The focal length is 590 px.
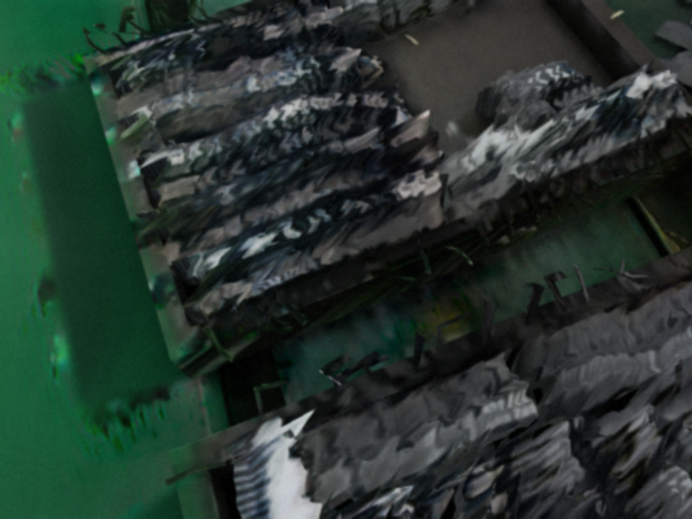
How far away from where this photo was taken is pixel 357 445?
13.76 inches

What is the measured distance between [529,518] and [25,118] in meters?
0.526

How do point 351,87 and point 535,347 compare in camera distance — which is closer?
point 535,347

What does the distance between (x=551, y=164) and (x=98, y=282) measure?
1.162ft

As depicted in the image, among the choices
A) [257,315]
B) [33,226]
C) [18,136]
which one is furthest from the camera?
[18,136]

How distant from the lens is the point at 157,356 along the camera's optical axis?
434mm

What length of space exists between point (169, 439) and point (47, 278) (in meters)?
0.169

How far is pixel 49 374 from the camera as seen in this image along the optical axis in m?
0.432

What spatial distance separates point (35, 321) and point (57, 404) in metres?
0.071

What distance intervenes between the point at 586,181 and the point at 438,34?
207 mm

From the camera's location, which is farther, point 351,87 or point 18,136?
point 18,136

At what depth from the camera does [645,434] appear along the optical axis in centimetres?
34.1

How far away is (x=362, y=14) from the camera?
514 mm

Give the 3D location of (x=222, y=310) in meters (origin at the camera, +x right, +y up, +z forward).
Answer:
(-0.081, -0.034, 0.391)

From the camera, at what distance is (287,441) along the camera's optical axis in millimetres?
340

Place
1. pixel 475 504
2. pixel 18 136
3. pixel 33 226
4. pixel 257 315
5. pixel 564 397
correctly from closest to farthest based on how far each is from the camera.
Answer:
pixel 475 504, pixel 564 397, pixel 257 315, pixel 33 226, pixel 18 136

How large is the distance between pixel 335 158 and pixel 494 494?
0.244 meters

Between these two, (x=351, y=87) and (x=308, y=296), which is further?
(x=351, y=87)

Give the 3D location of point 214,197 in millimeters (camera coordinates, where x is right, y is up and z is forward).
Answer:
(-92, 43, 418)

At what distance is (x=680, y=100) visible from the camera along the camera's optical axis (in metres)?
0.435

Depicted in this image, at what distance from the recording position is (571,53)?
0.515 metres

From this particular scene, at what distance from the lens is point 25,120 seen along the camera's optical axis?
0.543 m

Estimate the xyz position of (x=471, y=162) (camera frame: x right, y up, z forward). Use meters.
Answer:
(0.091, 0.070, 0.430)
